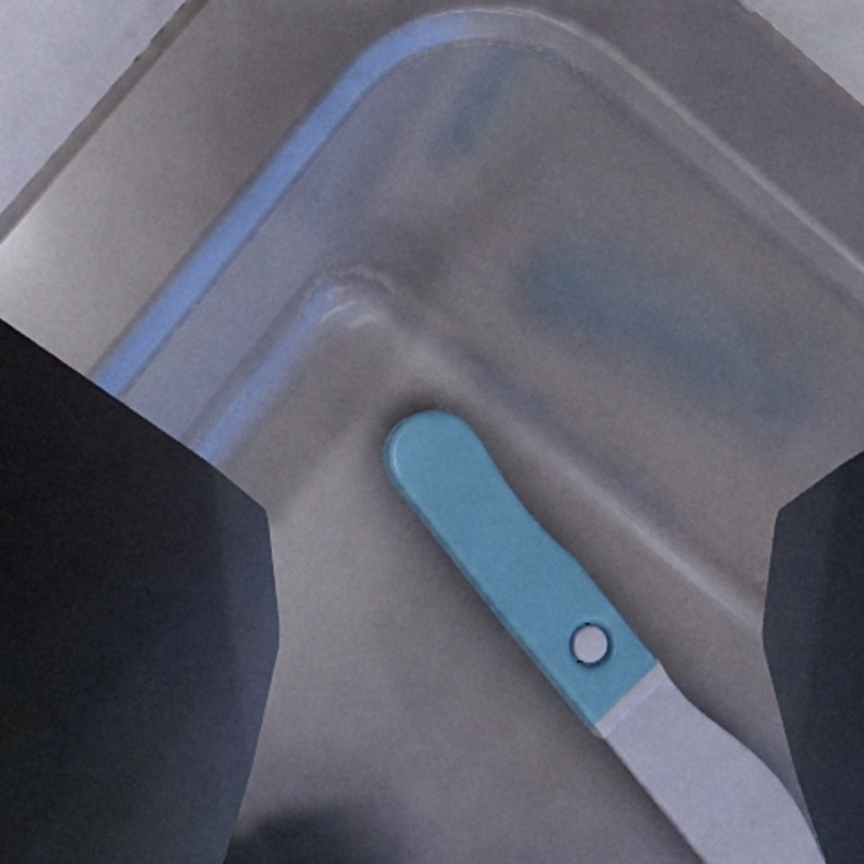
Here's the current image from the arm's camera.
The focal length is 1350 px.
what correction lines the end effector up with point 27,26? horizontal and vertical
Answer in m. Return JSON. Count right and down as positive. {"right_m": -0.041, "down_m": -0.030}
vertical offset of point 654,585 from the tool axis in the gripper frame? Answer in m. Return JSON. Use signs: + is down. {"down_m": 0.068}
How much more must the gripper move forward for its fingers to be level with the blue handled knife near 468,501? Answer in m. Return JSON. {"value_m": 0.083}
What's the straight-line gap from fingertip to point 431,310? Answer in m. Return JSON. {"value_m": 0.103}
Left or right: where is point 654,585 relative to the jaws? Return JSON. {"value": "right"}
